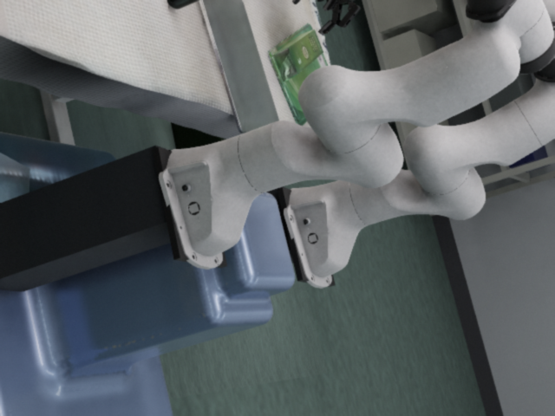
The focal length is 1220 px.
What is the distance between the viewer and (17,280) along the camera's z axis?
231.5 cm

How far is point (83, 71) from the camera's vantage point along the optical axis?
202.7 centimetres

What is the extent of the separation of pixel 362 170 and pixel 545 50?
1.198 ft

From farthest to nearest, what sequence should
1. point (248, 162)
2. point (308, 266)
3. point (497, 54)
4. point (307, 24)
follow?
point (307, 24)
point (308, 266)
point (248, 162)
point (497, 54)

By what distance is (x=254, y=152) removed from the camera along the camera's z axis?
6.847ft

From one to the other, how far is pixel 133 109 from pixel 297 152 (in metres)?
0.396

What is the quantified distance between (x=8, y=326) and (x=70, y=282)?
150 millimetres

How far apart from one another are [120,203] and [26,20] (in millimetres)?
412

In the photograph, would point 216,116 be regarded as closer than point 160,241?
No

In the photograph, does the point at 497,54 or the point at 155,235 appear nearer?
the point at 497,54

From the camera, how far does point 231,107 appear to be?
248.5 centimetres

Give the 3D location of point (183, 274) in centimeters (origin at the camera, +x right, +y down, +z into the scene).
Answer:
(-17.8, 12.6, 231.2)

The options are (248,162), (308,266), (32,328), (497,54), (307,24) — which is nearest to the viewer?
(497,54)

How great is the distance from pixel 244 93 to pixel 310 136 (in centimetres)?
46.0

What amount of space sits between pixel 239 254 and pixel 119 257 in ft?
0.754

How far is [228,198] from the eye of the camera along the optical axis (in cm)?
211.3

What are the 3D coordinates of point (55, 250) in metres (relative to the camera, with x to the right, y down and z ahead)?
(-0.405, 0.078, 2.226)

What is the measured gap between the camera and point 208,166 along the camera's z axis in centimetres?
210.8

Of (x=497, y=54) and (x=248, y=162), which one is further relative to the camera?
(x=248, y=162)

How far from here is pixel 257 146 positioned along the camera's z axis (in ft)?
6.847

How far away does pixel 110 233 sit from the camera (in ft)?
7.144

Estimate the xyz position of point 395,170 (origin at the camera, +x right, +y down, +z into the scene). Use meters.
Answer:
(0.203, -0.065, 2.098)

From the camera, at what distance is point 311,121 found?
201.1cm
